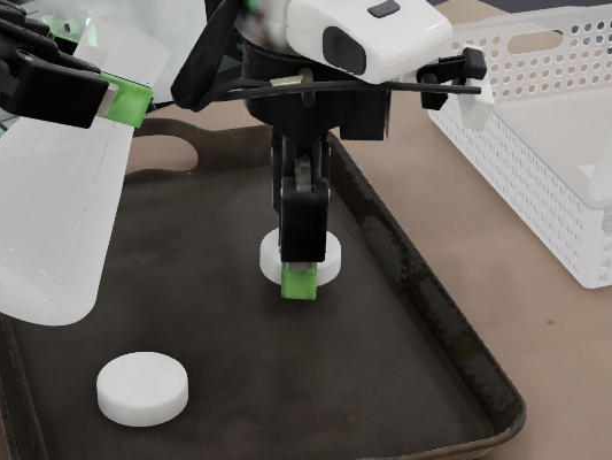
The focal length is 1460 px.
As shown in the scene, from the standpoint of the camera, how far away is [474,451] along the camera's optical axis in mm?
820

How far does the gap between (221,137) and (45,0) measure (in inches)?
19.41

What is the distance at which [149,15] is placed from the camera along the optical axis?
143.8 cm

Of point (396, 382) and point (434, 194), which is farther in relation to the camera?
point (434, 194)

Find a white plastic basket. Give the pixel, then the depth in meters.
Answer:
(590, 113), 1.203 meters

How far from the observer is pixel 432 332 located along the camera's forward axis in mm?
928

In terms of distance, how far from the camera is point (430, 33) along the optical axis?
2.689 feet

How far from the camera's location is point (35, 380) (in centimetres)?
88.6

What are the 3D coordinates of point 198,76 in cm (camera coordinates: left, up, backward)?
(6.1, 8.7, -82.7)

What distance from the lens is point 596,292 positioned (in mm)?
985

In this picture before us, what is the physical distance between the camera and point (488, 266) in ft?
3.314

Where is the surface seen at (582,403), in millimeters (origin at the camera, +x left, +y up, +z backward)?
(-168, -105, -883)

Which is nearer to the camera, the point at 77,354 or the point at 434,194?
the point at 77,354

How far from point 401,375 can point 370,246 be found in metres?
0.145

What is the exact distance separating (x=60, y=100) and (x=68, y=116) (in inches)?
0.48

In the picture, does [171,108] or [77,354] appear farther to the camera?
[171,108]

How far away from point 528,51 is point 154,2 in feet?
1.228

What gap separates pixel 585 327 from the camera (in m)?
0.950
